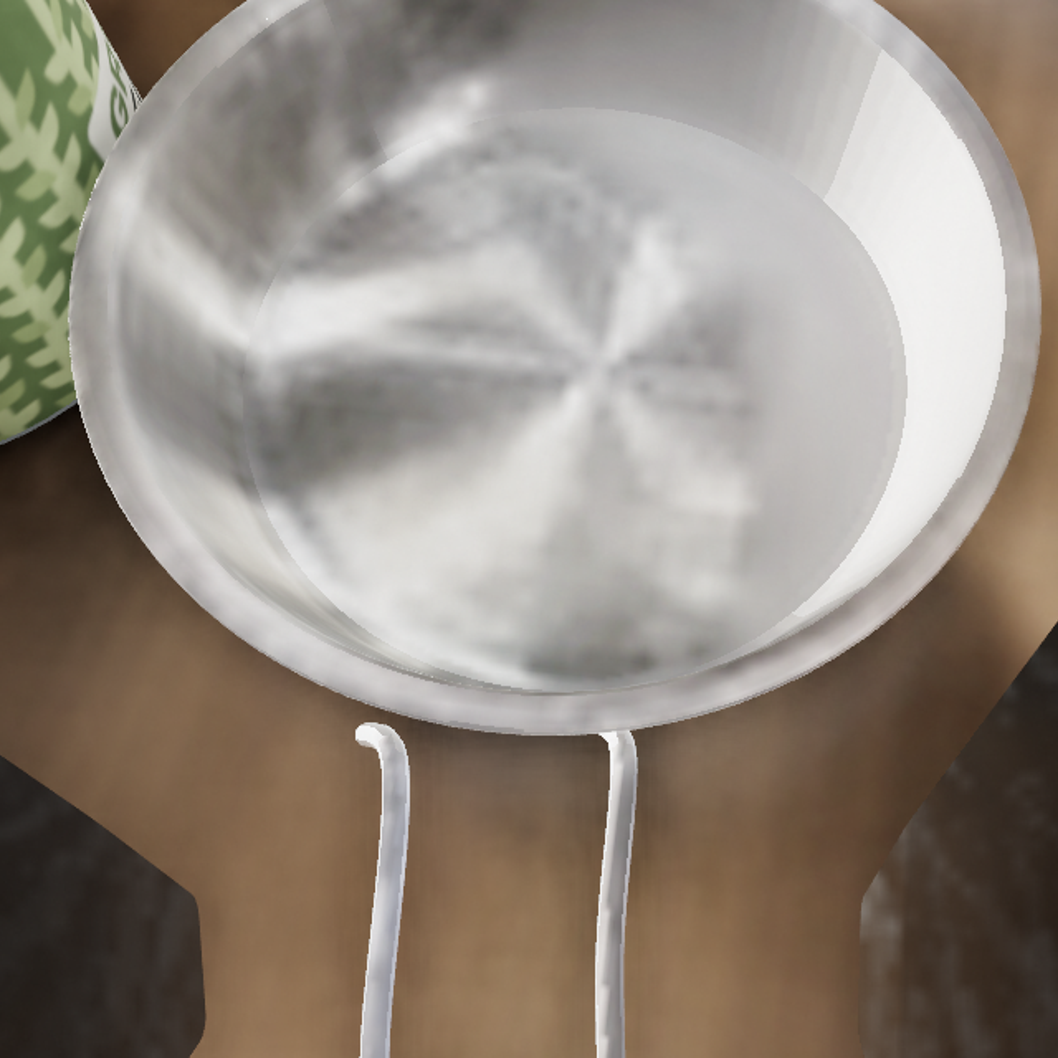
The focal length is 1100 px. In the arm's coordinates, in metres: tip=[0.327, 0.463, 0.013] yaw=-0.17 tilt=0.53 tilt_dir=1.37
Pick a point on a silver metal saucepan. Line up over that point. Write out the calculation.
Silver metal saucepan: at (404, 442)
Spot straight below the gripper: (552, 958)
Gap right in the picture ≈ -0.020 m
Gap up in the picture ≈ 0.056 m
Picture right, in the arm's axes = (cos(yaw), sin(yaw)) = (cos(-0.17), sin(-0.17)) = (0.986, -0.169)
Picture up, in the arm's axes = (-sin(yaw), cos(yaw)) = (0.169, 0.986)
Move = gap right * picture right + gap up * picture up = -0.020 * (0.986, -0.169) + 0.056 * (0.169, 0.986) = (-0.010, 0.059) m
Target = tip + move = (0.327, 0.463) + (-0.010, 0.059) = (0.317, 0.522) m
Length of the move = sqrt((-0.010)^2 + 0.059^2) = 0.060 m
Already lined up (within 0.02 m)? 0.060 >= 0.02, so no
